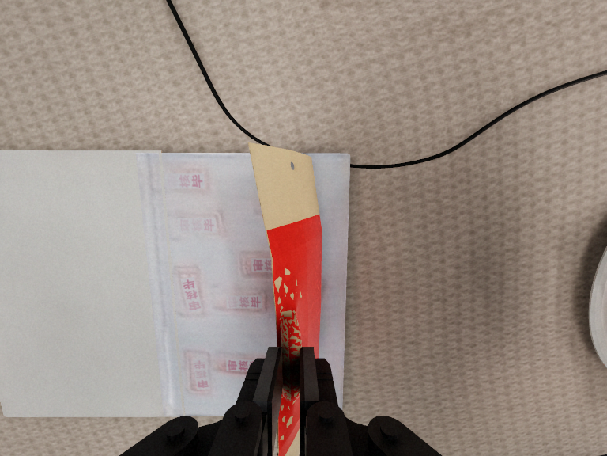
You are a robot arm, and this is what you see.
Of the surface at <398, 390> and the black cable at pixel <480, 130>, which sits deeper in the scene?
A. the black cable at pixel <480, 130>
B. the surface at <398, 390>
B
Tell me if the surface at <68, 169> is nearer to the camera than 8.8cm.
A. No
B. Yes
A
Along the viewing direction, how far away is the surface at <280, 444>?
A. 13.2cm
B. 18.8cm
A
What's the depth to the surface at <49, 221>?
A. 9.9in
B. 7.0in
B
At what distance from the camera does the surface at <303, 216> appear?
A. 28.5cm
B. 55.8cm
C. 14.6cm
C
